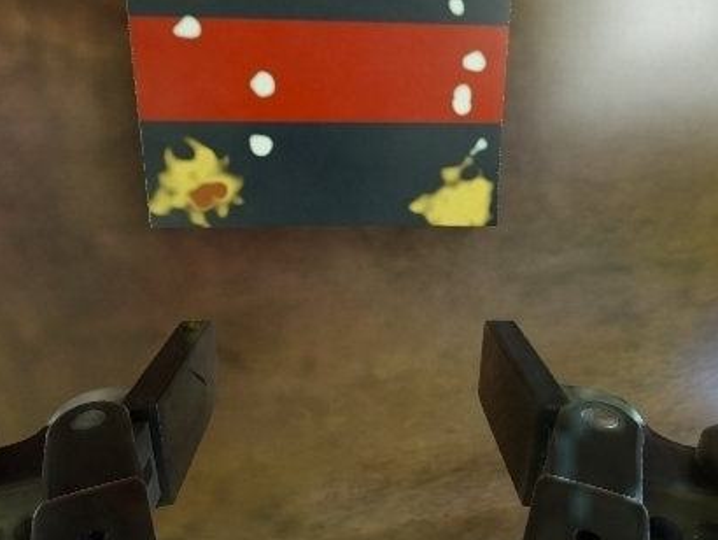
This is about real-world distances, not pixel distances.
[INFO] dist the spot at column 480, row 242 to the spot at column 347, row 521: 13.7 cm.
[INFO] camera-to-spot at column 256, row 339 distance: 20.4 cm.
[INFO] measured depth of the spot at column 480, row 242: 20.2 cm.
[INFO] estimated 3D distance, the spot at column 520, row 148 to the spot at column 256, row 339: 12.4 cm.
